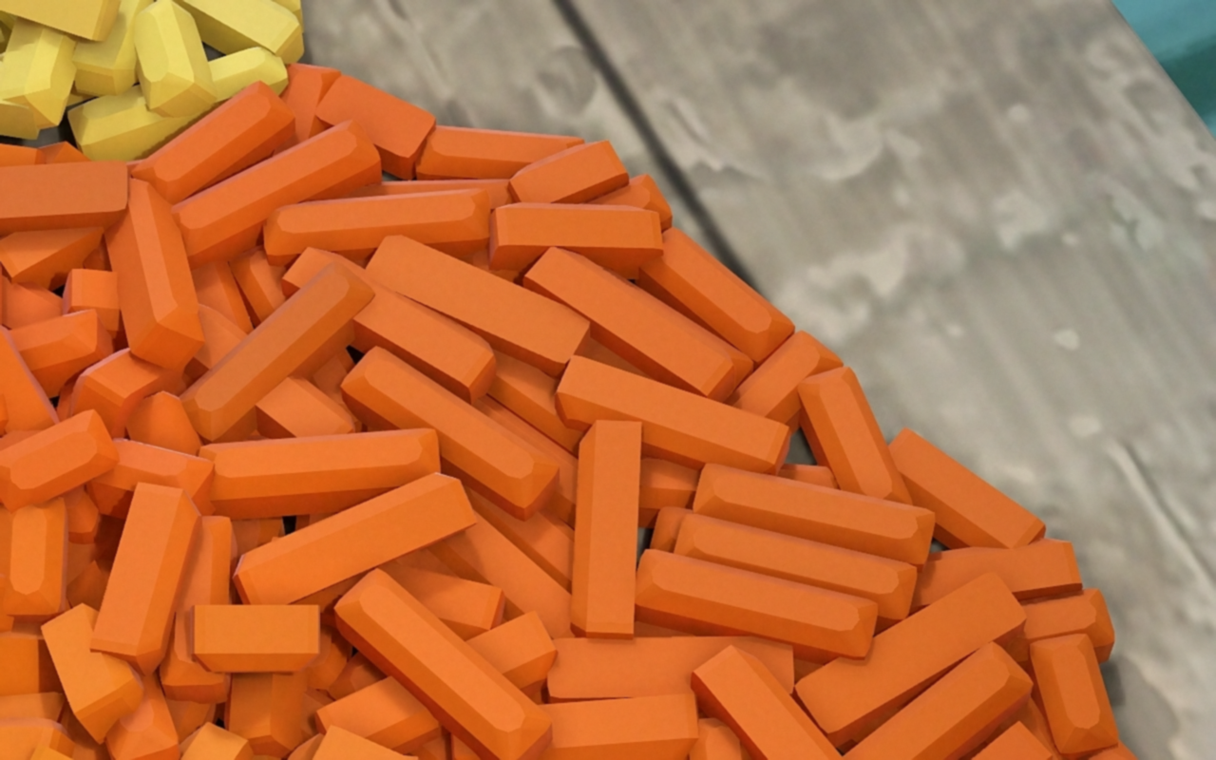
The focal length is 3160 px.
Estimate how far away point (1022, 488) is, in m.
0.390
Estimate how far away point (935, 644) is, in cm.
36.7
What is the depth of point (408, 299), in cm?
38.9
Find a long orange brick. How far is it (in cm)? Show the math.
Position in the image: (262, 366)
Edges: (196, 432), (364, 281)
Span in the image = √((364 − 196)² + (432 − 281)²) = 226 px
Real span ≈ 2.8 cm
Distance = focal length × real span / span in the image = 3160 × 2.8 / 226 = 39.2 cm
